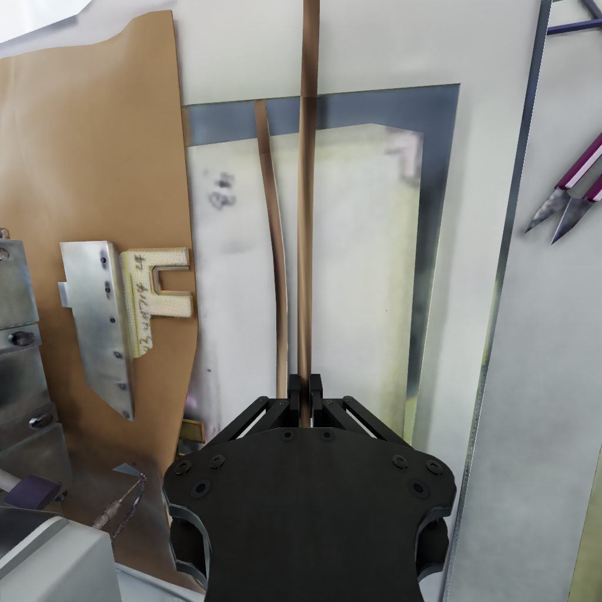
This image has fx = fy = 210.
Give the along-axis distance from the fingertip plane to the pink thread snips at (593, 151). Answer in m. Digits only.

0.009

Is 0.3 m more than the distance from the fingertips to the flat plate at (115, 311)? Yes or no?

yes

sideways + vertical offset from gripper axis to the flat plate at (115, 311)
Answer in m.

0.163 left, 0.038 up

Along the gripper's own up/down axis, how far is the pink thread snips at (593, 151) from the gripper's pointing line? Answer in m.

0.143 up

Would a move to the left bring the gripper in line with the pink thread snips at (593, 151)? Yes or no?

no

